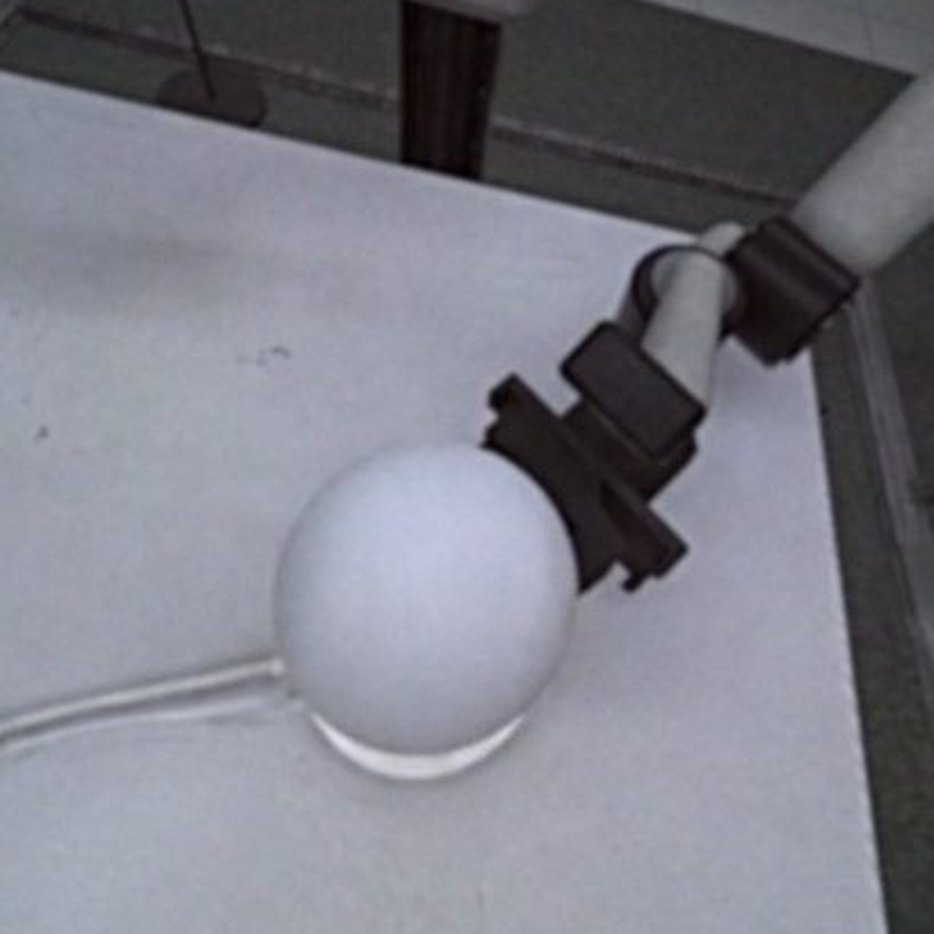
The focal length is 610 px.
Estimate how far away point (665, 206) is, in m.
1.462
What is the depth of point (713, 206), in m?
1.495
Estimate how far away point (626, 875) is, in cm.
29.1
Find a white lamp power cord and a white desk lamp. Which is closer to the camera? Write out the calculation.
White lamp power cord: pixel (101, 699), depth ≈ 27.9 cm
White desk lamp: pixel (412, 569), depth ≈ 13.7 cm
Depths: 13.7 < 27.9
Answer: white desk lamp
